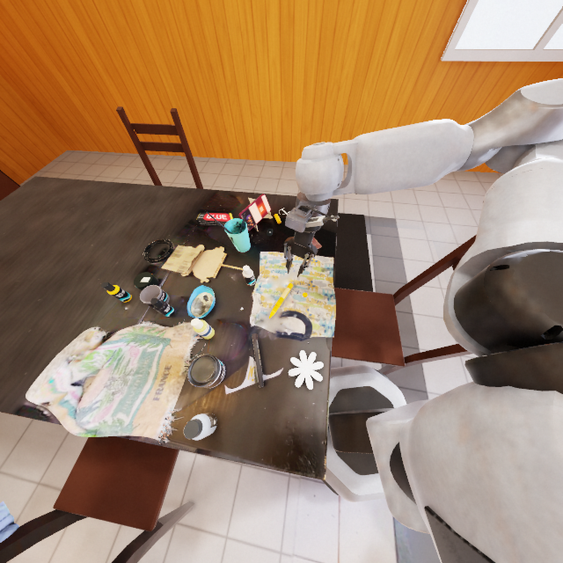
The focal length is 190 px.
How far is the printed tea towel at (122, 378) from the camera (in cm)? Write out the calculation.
True size ~ 39.7 cm
Edges: (41, 373), (183, 383)
Size in pixels = sqrt((183 - 41)**2 + (383 - 373)**2) = 142 px
Distance from the camera = focal length * true size / size in pixels = 190 * 39.7 / 142 = 53.1 cm
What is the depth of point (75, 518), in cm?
69.2
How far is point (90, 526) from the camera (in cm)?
93.5
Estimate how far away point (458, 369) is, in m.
1.252
